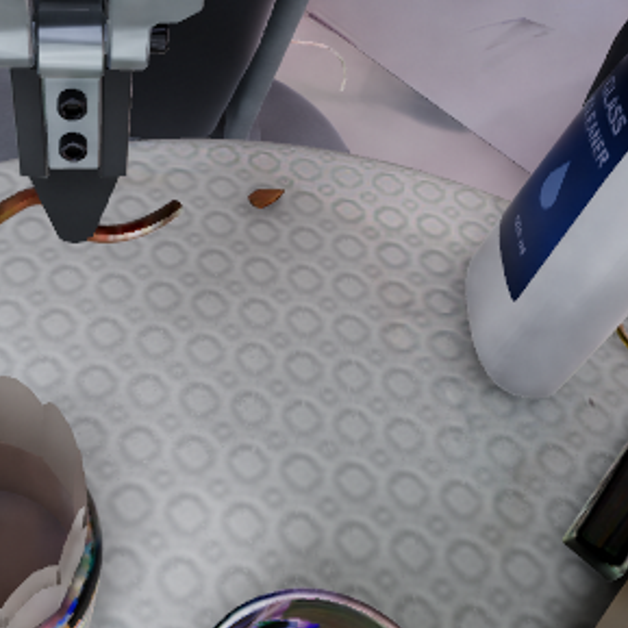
How much depth separates point (618, 98) from point (481, 85)? (Unit: inches) Return JSON.
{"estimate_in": 45.2}
depth of point (466, 81)
(Unit: inches) Return JSON.
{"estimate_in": 57.2}
I want the depth gap: how far behind point (144, 42) is point (242, 11)? (Unit: inches) Return JSON.
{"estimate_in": 17.6}
what depth is point (585, 185) at
(Unit: inches) Return JSON.
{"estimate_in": 11.8}
I want to know how far point (350, 616) is from the camera. (Unit: inches) Return JSON.
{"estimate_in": 8.9}
Can you measure point (144, 42) to point (242, 11)? (Unit: inches) Return JSON.
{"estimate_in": 18.8}
